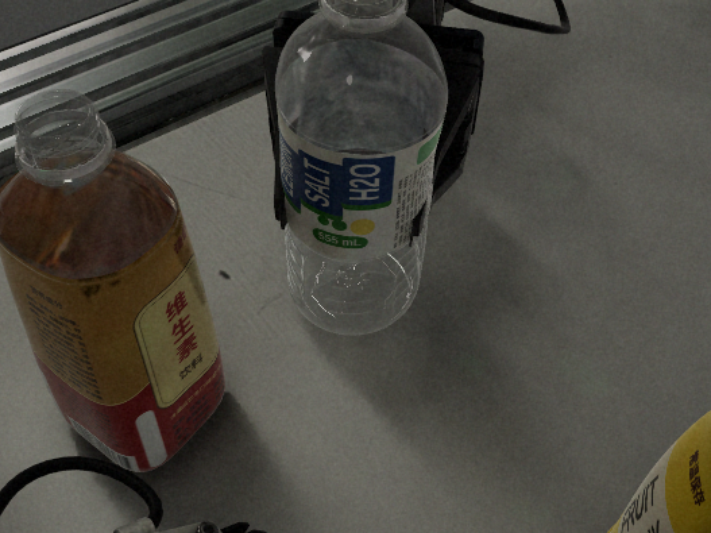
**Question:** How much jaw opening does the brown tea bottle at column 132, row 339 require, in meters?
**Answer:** 0.071 metres

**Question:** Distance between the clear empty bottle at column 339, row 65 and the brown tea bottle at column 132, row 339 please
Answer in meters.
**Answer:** 0.128 metres

